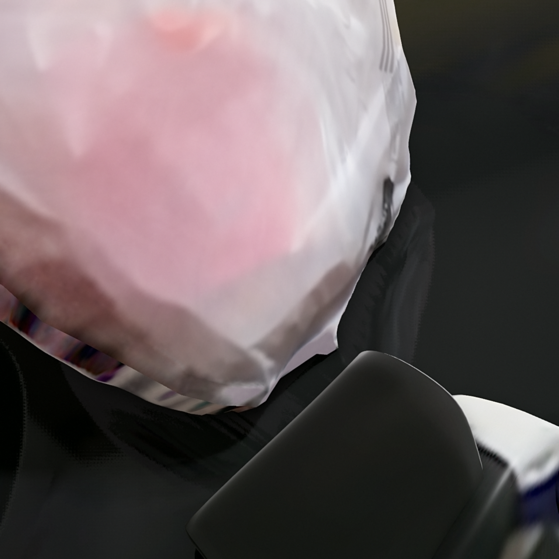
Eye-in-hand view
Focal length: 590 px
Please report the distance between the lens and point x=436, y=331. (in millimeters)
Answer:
Close to 228 mm.
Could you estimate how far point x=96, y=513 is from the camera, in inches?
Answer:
Roughly 8.6 in.
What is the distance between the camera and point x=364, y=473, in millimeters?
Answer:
It's about 127 mm away.
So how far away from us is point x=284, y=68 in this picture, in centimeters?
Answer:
Roughly 18.3 cm.
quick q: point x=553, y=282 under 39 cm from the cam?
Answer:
yes
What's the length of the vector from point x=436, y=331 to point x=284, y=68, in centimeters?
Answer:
About 11.3 cm, straight-line.
